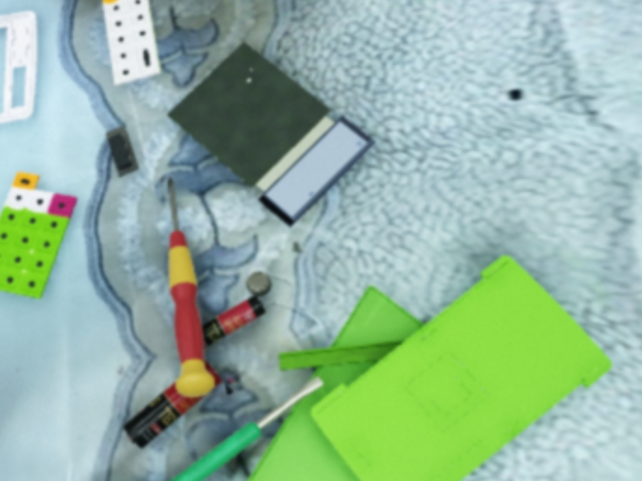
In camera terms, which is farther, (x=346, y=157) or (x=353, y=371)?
(x=346, y=157)

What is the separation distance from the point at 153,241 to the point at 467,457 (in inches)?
7.19

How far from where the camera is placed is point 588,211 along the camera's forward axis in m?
0.463

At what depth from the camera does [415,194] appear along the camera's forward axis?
0.479 metres

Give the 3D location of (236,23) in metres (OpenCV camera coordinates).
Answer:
(-0.046, -0.117, 0.535)

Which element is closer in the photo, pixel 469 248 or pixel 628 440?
pixel 628 440

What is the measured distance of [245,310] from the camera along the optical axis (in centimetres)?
45.5

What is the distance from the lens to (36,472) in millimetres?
448

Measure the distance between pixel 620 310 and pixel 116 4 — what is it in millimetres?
311

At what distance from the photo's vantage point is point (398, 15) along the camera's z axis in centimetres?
52.2

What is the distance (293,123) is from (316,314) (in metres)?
0.101

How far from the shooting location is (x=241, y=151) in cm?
49.7

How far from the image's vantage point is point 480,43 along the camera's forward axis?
1.665 feet

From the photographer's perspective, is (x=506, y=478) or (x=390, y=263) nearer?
(x=506, y=478)

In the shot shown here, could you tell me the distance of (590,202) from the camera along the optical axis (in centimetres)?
46.5

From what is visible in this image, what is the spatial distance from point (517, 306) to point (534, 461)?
0.067 metres

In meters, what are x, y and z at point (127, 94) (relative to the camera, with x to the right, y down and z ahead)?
(-0.103, -0.078, 0.527)

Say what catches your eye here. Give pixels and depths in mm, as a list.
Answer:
- dark green circuit board [228,114]: 506 mm
- green cover [506,371]: 433 mm
- red black battery [146,418]: 436 mm
- green perforated rectangle [23,226]: 499 mm
